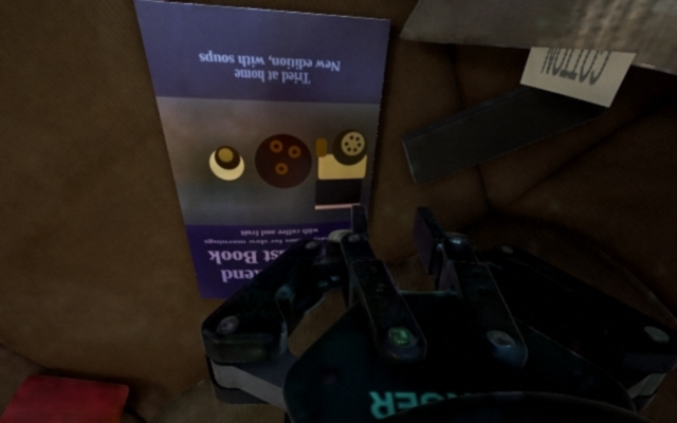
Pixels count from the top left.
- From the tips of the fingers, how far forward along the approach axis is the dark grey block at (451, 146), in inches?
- 2.8 inches
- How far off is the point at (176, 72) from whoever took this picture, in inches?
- 7.3 inches
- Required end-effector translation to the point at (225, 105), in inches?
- left by 4.2 inches, up by 2.4 inches and forward by 2.1 inches
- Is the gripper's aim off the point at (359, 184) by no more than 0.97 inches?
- yes
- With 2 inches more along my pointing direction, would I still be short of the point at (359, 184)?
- yes
